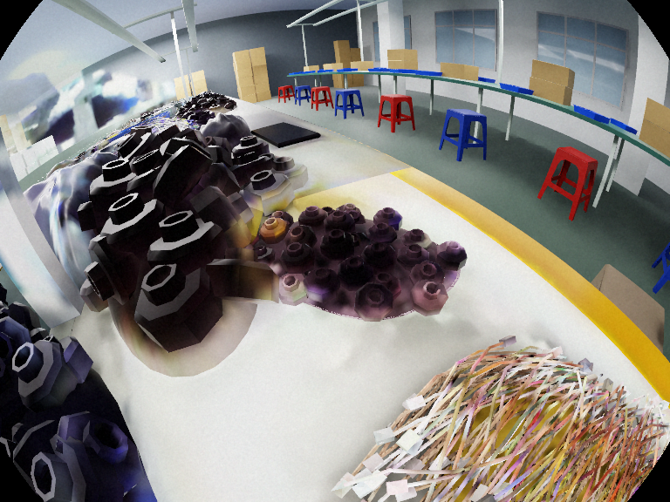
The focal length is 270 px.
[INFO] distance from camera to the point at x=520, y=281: 151 mm
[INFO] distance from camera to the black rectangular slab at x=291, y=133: 436 mm
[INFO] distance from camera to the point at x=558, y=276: 149 mm
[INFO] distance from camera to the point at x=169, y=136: 185 mm
